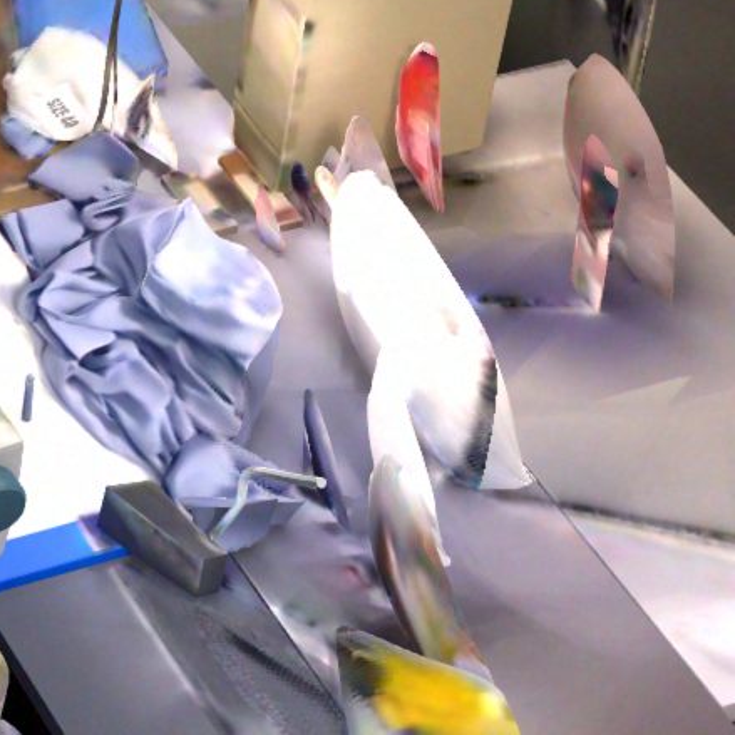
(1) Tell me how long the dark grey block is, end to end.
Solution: about 0.18 m
